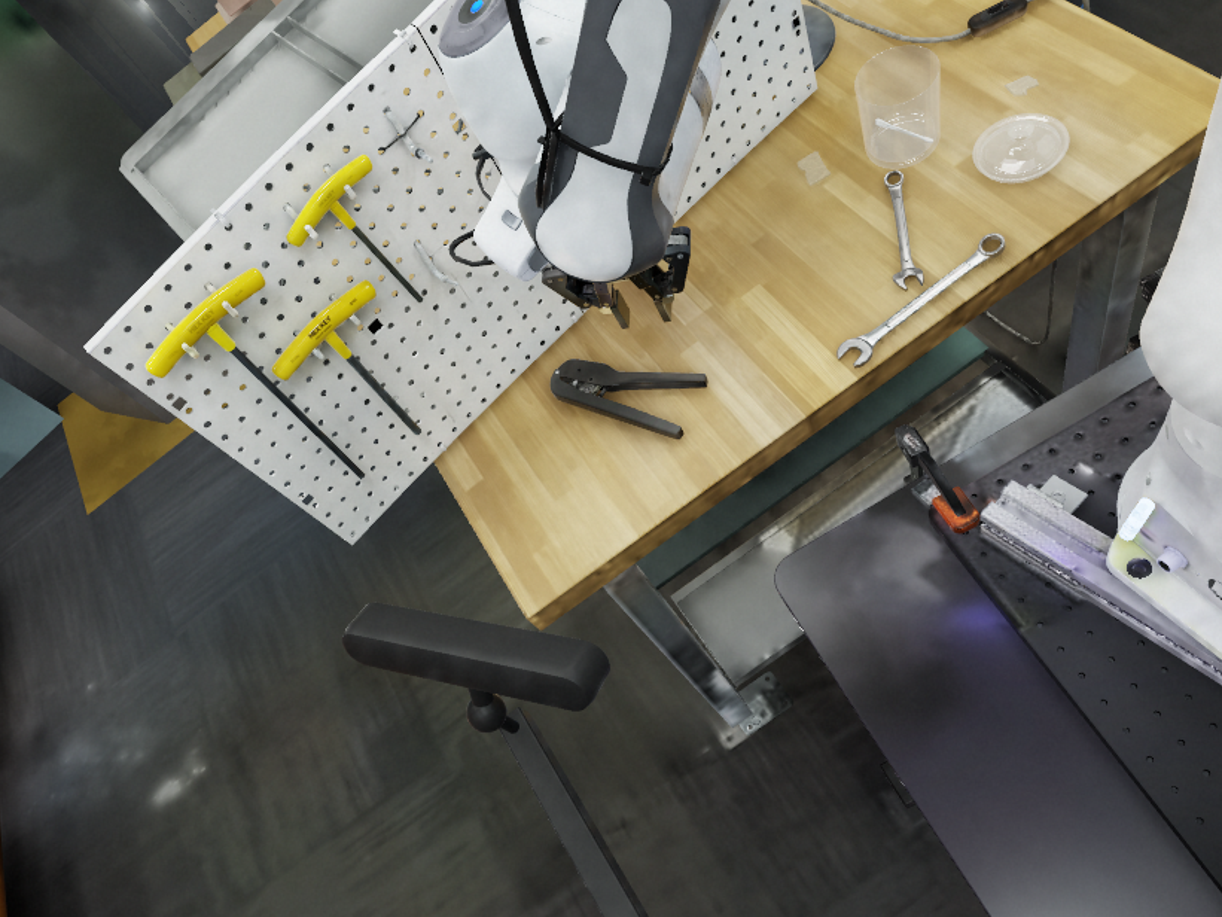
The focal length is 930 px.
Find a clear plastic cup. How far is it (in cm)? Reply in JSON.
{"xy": [914, 78], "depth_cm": 103.7}
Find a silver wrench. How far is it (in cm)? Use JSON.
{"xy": [856, 343], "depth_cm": 98.5}
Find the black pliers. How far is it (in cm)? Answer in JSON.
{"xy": [590, 380], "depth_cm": 109.0}
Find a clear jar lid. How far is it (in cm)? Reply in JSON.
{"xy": [1024, 160], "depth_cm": 98.9}
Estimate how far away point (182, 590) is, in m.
2.291
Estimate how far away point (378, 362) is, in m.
1.014
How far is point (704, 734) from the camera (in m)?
1.647
